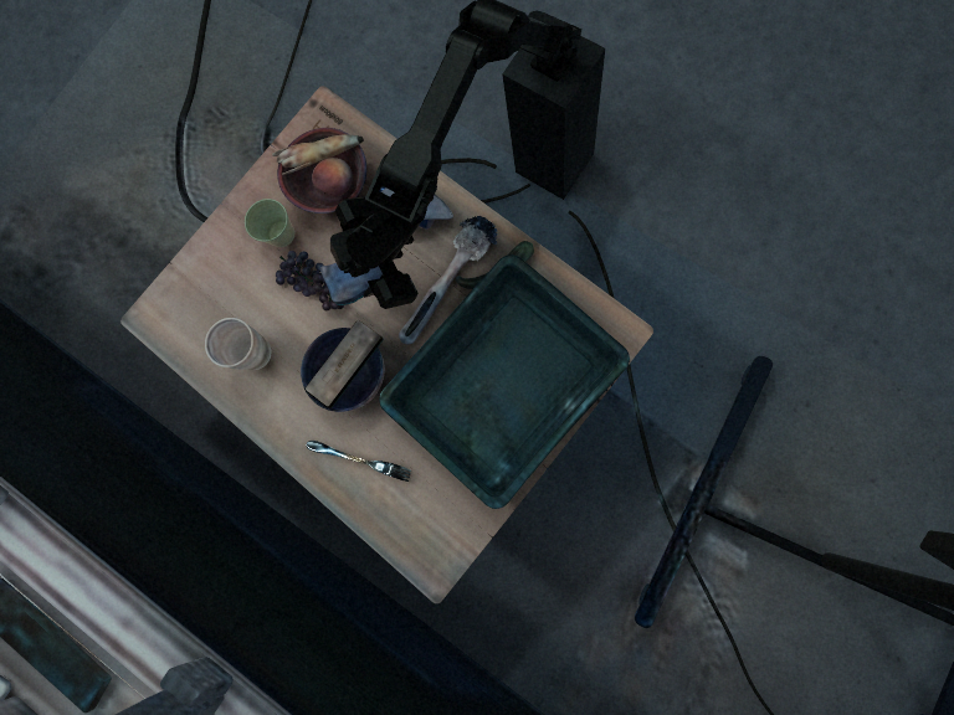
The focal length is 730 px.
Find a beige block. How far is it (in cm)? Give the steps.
Pixel: (334, 379)
Edges: (317, 399), (371, 329)
Apparent size = √((371 - 317)² + (399 - 329)²) = 88 px
Real size ≈ 14.7 cm
Distance from the camera = focal length × real size / apparent size = 730 × 14.7 / 88 = 121.9 cm
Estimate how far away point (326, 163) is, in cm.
129.8
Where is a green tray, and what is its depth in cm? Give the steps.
Pixel: (495, 354)
Edges: (435, 457), (572, 301)
Apparent size = √((572 - 435)² + (457 - 301)²) = 208 px
Real size ≈ 34.4 cm
Distance from the camera = focal length × real size / apparent size = 730 × 34.4 / 208 = 120.7 cm
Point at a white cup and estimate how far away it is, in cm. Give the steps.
Pixel: (250, 353)
Edges: (205, 343), (268, 343)
Apparent size = 268 - 205 = 63 px
Real size ≈ 10.6 cm
Distance from the camera = focal length × real size / apparent size = 730 × 10.6 / 63 = 122.8 cm
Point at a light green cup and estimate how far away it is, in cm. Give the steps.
Pixel: (260, 224)
Edges: (245, 222), (290, 222)
Apparent size = 290 - 245 = 45 px
Real size ≈ 8.5 cm
Distance from the camera = focal length × real size / apparent size = 730 × 8.5 / 45 = 137.9 cm
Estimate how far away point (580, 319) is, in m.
1.202
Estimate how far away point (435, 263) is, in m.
1.321
